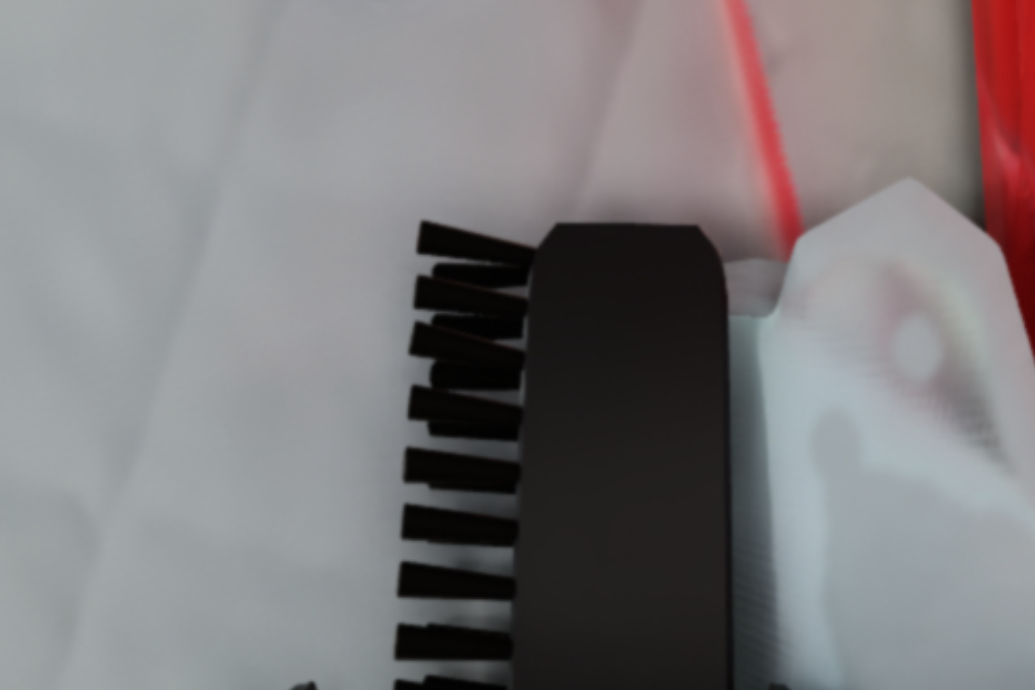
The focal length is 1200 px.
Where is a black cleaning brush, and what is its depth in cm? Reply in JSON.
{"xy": [583, 533], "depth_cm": 13.3}
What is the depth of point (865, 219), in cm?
13.6
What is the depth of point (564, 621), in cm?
13.2
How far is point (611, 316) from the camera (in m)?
0.14
